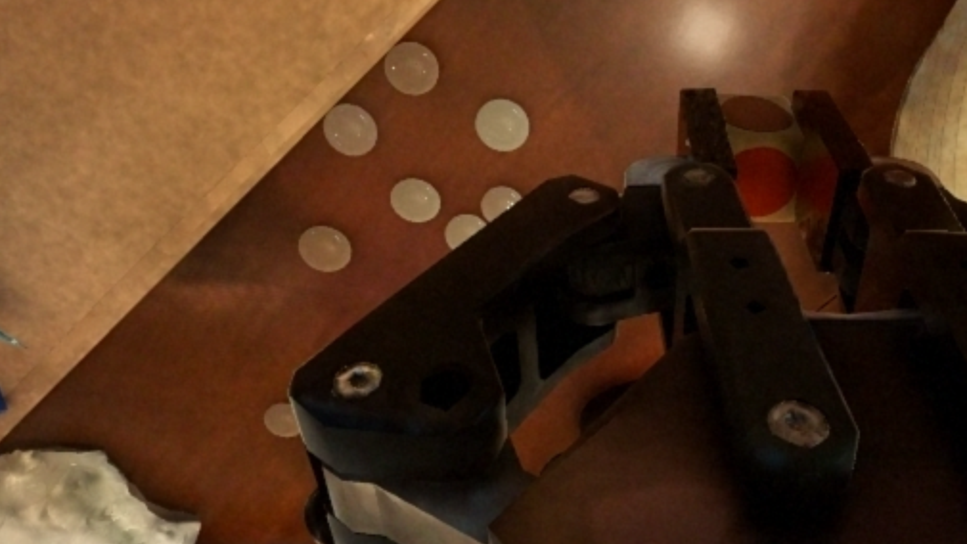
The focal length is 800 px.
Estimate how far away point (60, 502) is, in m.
0.402
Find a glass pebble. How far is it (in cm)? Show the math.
Position in the image: (320, 240)
Endpoints: (298, 249), (350, 249)
Apparent size = 350 - 298 = 52 px
Actual size ~ 2.1 cm
Distance from the camera = focal length * actual size / apparent size = 800 * 2.1 / 52 = 32.3 cm
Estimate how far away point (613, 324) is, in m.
0.132
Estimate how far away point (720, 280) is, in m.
0.096
